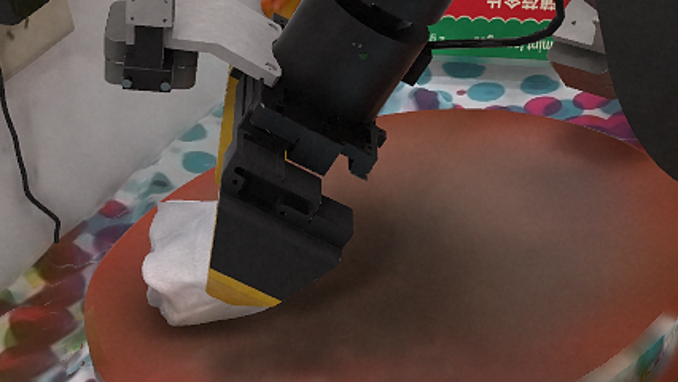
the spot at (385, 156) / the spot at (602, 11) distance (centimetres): 44.6
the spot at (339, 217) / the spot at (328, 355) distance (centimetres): 7.5
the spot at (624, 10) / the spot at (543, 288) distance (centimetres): 33.3
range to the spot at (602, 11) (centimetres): 49.3
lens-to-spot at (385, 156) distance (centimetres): 93.5
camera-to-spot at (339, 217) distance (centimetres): 74.2
